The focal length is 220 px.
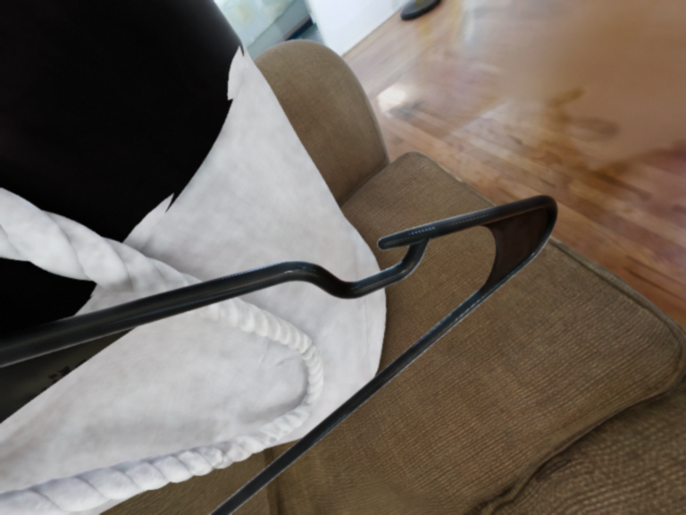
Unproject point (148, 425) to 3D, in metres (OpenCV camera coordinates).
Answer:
(-0.127, 0.110, 0.142)

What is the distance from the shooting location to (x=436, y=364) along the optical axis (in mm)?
316

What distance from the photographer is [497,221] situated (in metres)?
0.10

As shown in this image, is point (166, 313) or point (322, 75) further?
point (322, 75)

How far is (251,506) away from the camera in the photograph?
0.31 meters

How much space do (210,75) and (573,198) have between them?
110.4 cm

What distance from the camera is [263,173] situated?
0.442ft

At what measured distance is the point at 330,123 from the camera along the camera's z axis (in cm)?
41.7

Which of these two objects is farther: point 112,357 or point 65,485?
point 112,357

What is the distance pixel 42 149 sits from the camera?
0.06m

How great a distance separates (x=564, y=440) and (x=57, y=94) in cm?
47.4

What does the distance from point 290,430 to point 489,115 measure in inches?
56.56

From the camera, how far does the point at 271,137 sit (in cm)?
14.3

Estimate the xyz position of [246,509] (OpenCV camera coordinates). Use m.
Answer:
(-0.136, 0.356, 0.308)

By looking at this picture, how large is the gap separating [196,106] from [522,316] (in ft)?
1.31

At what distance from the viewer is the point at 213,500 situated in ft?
0.94

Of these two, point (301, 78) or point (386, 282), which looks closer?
point (386, 282)
